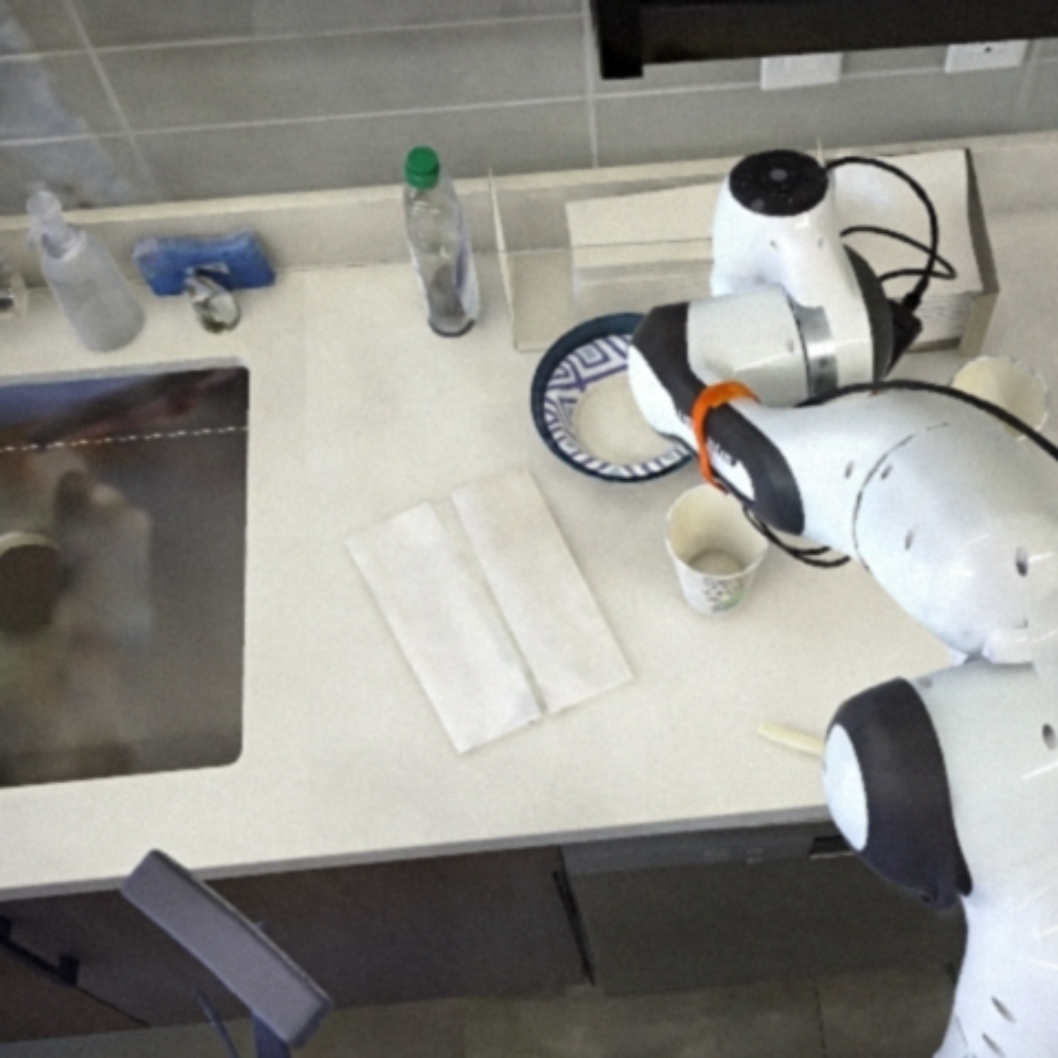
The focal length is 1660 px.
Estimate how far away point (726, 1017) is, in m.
2.164
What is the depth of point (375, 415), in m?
1.561
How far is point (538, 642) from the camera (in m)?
1.461
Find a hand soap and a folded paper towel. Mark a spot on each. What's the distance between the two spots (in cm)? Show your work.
Hand soap: at (113, 300), depth ≈ 154.0 cm
Folded paper towel: at (477, 563), depth ≈ 149.5 cm
Difference across the image ≈ 42.1 cm
Depth difference = 154.0 - 149.5 = 4.5 cm
Straight-line distance = √(difference across the image² + depth difference²) = √(42.1² + 4.5²) = 42.3 cm
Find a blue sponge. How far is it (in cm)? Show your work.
Position in the image: (203, 256)
Opposite edges: (137, 268), (266, 256)
Span in pixels = √((266 - 137)² + (268 - 256)²) = 130 px
Physical span ≈ 12.0 cm
Depth = focal length × physical span / span in pixels = 1660 × 12.0 / 130 = 153.2 cm
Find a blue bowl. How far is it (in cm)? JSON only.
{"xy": [565, 347], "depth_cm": 152.8}
